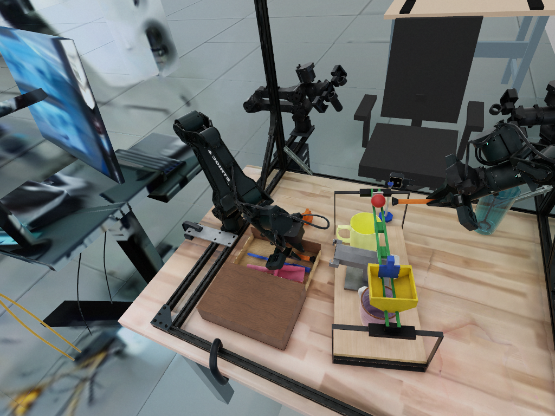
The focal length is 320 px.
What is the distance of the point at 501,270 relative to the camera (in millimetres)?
861

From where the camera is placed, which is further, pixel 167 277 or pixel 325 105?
pixel 325 105

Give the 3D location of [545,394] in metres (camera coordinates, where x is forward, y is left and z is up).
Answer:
(0.649, -0.546, -0.380)

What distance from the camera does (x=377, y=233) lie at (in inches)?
29.68

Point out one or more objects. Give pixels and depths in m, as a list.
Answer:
- yellow container [409, 300]: 0.571 m

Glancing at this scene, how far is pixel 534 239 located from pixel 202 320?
0.97 metres

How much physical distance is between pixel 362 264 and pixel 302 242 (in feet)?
0.79

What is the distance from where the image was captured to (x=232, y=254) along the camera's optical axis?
3.345 ft

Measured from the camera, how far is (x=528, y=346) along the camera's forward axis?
71.6 centimetres

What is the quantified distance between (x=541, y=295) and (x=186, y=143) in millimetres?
997

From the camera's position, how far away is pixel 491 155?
0.66 meters

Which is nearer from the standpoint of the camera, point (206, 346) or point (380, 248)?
point (380, 248)

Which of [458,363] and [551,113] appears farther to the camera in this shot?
[551,113]

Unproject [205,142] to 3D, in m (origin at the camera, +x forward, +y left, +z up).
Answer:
(0.792, 0.179, 0.163)

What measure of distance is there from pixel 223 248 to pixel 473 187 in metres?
0.72

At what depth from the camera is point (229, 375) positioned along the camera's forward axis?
29.65 inches

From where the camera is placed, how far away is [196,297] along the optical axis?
89.7 centimetres

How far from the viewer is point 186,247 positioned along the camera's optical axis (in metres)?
1.07
